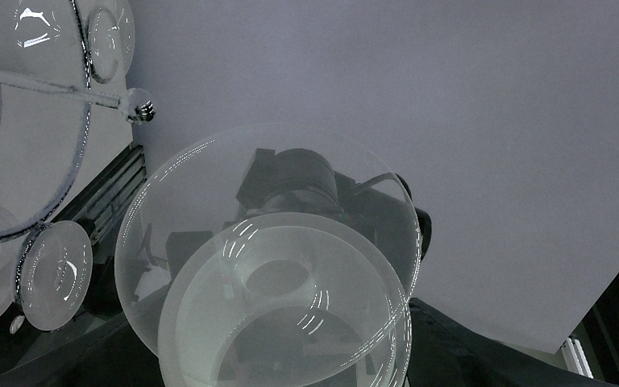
### How far do the fingertips need to slide left or right to match up with the silver wine glass rack located at (135, 110)?
Left by 6.0 cm.

### In gripper-forward terms, how far away is the silver wine glass rack located at (135, 110) from the tips?
6.9 cm.

